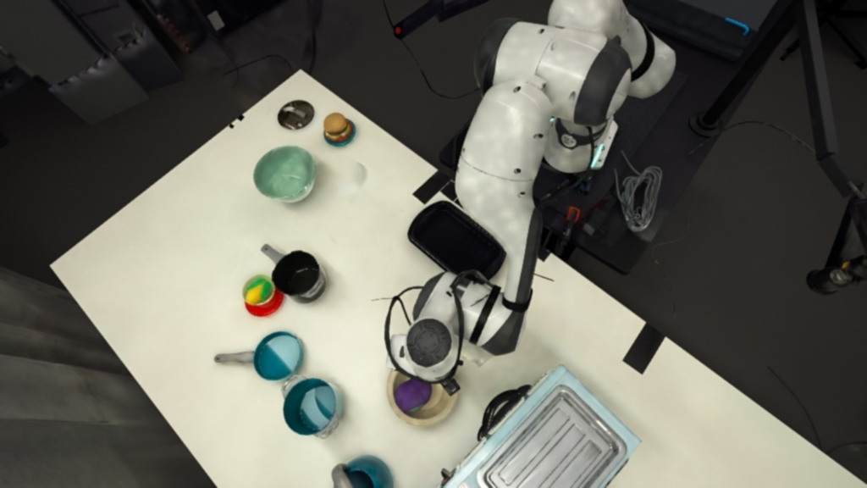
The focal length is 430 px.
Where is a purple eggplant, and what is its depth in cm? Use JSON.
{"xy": [409, 402], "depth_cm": 90.0}
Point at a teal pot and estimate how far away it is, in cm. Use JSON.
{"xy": [314, 402], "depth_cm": 97.9}
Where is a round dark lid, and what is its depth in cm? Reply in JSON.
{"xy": [295, 119], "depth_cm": 130.3}
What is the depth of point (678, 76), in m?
1.266
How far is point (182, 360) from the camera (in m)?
1.038
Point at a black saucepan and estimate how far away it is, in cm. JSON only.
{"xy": [300, 280], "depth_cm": 110.2}
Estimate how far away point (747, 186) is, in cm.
198.7
